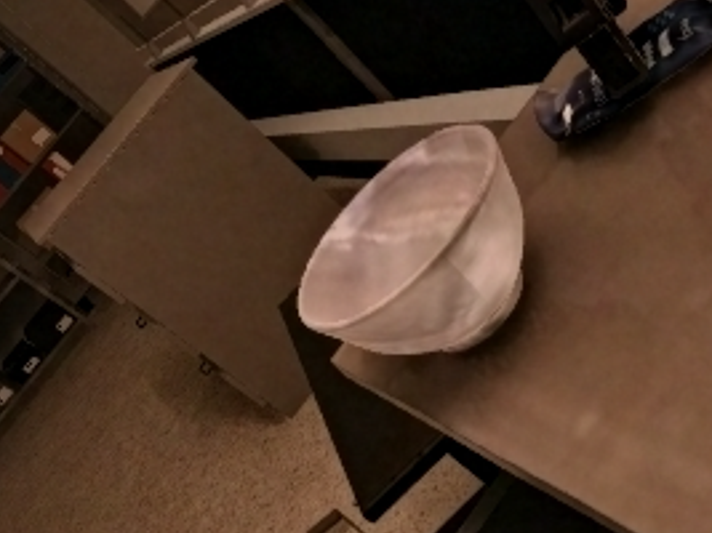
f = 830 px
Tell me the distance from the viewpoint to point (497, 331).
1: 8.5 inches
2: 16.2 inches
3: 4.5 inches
2: 16.2 inches
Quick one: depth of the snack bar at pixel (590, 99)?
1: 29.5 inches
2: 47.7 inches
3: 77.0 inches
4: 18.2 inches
4: 18.2 inches
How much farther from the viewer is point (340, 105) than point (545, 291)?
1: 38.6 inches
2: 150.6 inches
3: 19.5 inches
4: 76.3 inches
4: 76.3 inches
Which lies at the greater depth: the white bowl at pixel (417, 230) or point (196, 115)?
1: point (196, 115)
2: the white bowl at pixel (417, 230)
1: point (196, 115)
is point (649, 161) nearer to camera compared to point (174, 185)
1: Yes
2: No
1: Yes
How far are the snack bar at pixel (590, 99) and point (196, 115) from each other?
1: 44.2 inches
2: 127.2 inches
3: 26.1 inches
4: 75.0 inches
4: 75.0 inches
